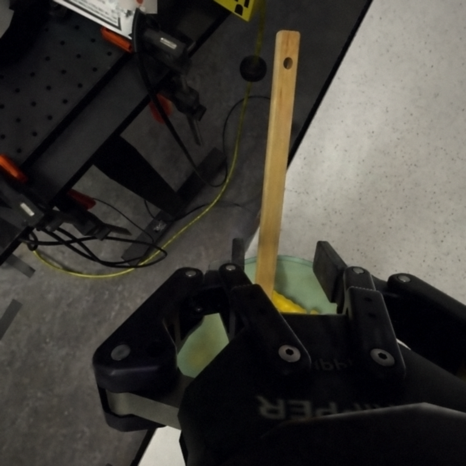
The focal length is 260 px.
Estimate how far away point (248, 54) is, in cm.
123.6
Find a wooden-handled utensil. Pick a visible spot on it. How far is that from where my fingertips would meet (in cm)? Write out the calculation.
Where the fingertips would meet: pixel (278, 251), depth: about 17.3 cm
Wooden-handled utensil: pixel (268, 266), depth: about 20.6 cm
Forward = object depth - fingertip depth = 20.6 - 17.3 = 3.3 cm
Right of the fingertips: about -0.2 cm
Down from the fingertips: about 1.4 cm
Distance = sqrt(forward^2 + right^2 + down^2) = sqrt(3.3^2 + (-0.2)^2 + 1.4^2) = 3.6 cm
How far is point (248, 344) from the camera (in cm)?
8.4
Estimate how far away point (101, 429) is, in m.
1.108
